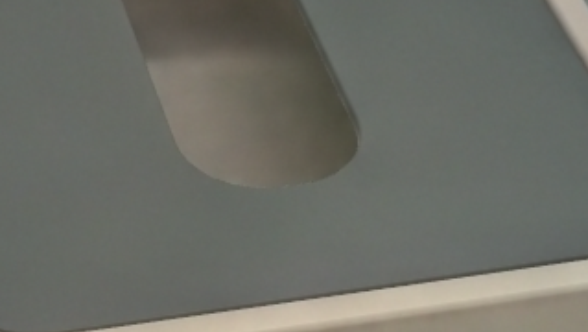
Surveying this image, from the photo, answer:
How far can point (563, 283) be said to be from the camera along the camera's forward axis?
341 millimetres

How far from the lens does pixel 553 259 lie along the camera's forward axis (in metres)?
0.35

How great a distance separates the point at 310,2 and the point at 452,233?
6.0 cm

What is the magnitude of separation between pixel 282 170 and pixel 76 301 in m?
0.12

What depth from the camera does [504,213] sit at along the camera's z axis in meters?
0.35

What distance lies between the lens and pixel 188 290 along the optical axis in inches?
13.17

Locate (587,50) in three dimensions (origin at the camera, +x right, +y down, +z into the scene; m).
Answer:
(0.048, -0.019, 0.385)

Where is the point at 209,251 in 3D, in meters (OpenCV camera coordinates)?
(-0.013, 0.013, 0.341)

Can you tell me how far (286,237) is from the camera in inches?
13.58

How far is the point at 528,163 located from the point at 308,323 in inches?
2.06

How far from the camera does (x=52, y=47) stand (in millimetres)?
376

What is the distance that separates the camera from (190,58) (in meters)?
0.47

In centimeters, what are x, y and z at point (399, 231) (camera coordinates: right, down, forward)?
(1.6, 1.0, 34.8)

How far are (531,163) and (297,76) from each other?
11.5 cm

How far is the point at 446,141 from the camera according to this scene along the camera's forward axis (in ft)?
1.20

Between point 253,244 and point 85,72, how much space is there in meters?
0.05

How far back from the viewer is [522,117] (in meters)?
0.37
